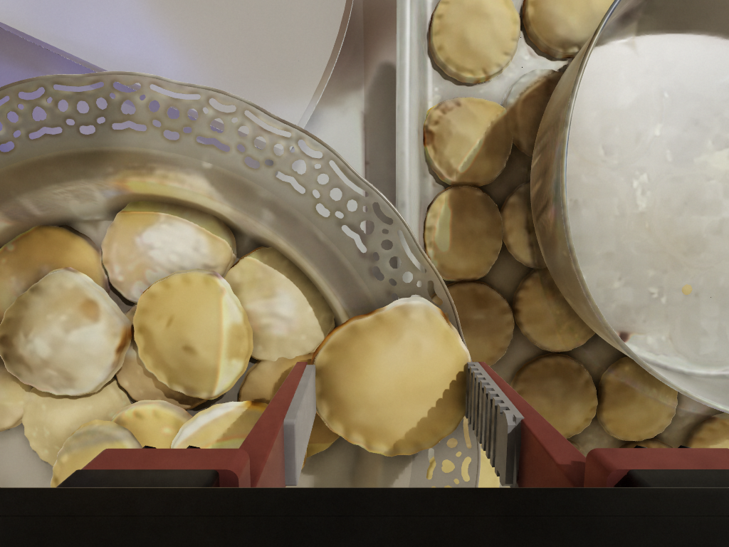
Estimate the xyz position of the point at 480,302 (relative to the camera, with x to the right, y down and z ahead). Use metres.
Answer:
(0.073, 0.018, 0.244)

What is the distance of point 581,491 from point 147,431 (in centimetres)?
17.2

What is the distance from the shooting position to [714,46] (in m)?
0.226

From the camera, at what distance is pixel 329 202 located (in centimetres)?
15.1

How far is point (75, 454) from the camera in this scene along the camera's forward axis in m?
0.163

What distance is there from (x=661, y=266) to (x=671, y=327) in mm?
37

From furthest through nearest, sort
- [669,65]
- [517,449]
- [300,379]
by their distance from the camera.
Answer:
[669,65] → [300,379] → [517,449]

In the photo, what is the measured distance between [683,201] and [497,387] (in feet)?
0.661

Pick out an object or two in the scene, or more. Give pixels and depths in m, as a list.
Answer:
- floury yellow pastry (189, 240): 0.166 m
- silver serving dish (127, 167): 0.152 m
- floury pale pastry (62, 340): 0.159 m

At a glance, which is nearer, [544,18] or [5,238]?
[5,238]

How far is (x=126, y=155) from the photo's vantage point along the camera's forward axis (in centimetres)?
15.2

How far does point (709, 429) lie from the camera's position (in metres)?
0.250

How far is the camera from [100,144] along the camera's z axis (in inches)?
5.98

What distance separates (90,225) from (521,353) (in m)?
0.250

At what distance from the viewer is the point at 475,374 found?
0.127m

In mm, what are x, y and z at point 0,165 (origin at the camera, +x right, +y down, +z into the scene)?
(-143, -42, 153)

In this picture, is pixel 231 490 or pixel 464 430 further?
pixel 464 430

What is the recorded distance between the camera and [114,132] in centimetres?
15.1
